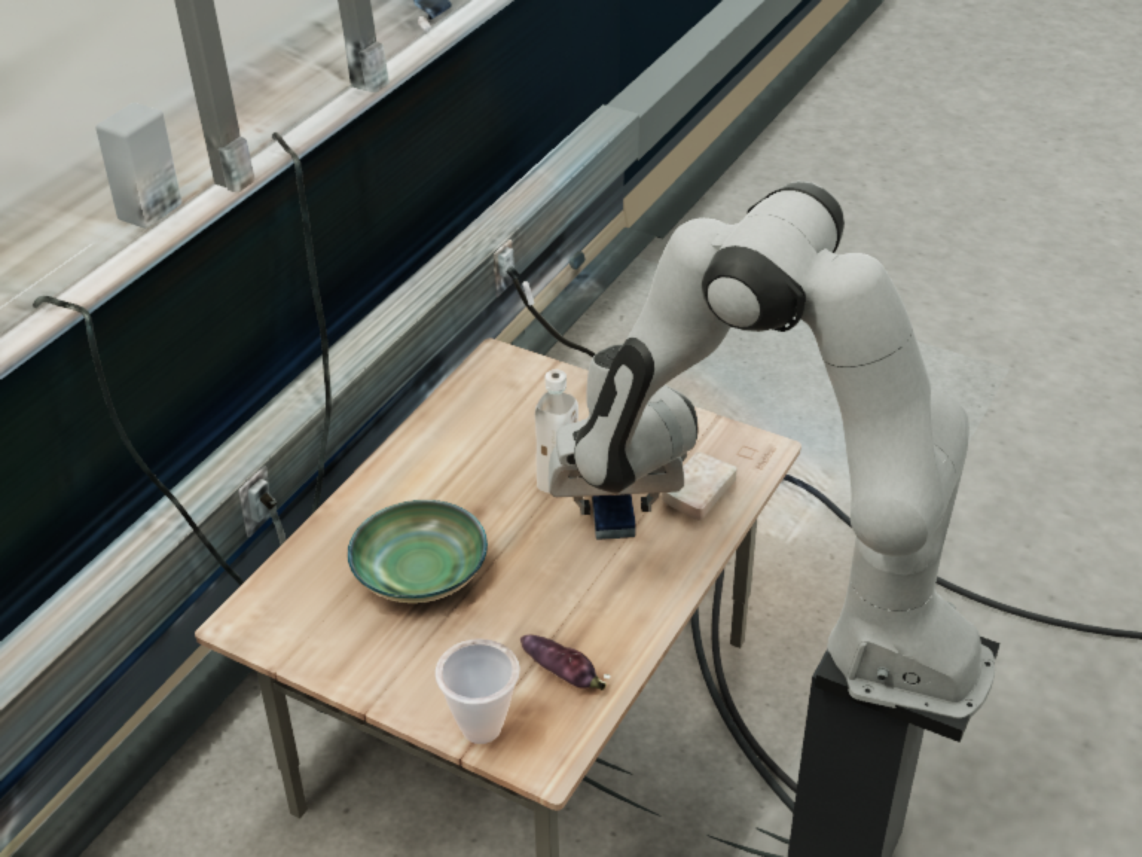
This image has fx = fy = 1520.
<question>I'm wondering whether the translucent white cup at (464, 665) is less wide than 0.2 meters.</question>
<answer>Yes.</answer>
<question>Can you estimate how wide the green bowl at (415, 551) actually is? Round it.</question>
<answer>0.2 meters.</answer>
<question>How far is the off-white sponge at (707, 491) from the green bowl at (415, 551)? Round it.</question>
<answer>0.5 meters.</answer>
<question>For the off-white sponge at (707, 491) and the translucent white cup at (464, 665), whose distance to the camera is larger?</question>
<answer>The off-white sponge.</answer>
